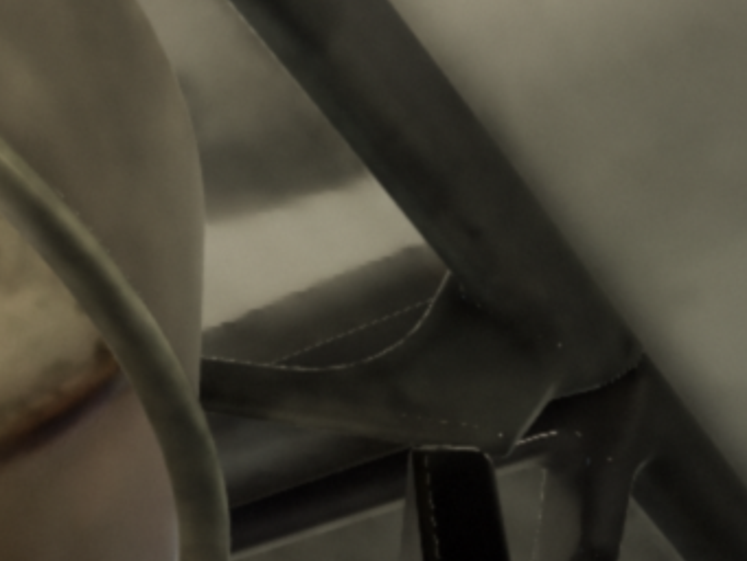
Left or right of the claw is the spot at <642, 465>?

right

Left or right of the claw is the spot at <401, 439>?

right

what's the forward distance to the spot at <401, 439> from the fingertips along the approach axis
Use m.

0.051m

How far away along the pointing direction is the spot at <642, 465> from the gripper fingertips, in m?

0.062m

